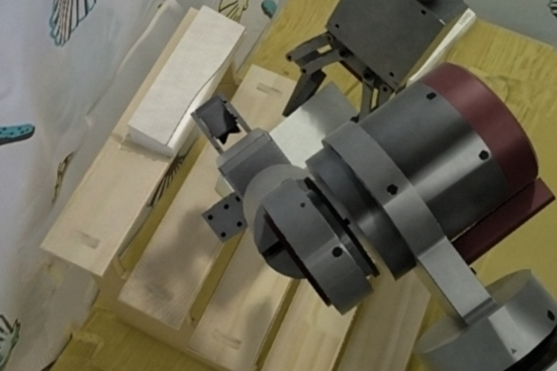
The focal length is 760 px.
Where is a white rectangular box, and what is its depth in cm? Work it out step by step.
Position in the image: (194, 53)
Edges: (147, 147), (224, 15)
Size in pixels = sqrt((224 - 147)**2 + (147 - 15)**2) = 153 px
Actual size ~ 16.3 cm
Depth = focal length * actual size / size in pixels = 760 * 16.3 / 153 = 81.0 cm
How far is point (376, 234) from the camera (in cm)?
31.0
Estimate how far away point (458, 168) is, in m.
0.311
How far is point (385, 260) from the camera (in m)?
0.314
